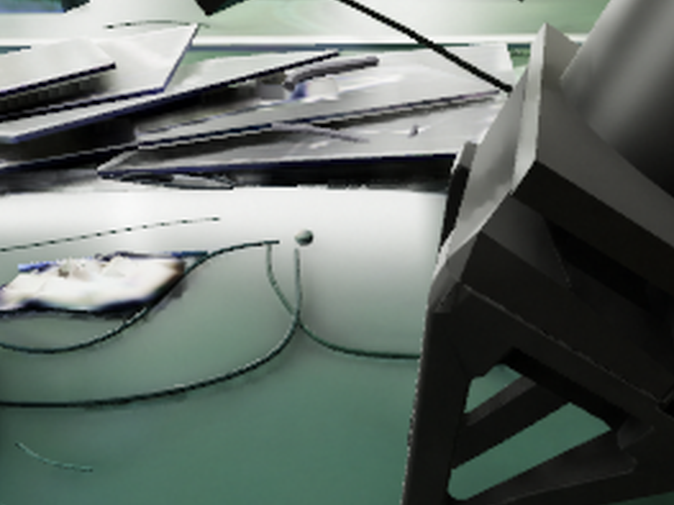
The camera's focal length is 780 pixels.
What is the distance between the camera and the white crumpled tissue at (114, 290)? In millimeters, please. 346 mm.
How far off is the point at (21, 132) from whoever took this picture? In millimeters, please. 473 mm.
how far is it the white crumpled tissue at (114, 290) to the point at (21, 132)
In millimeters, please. 166 mm.
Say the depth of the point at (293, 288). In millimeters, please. 359 mm.
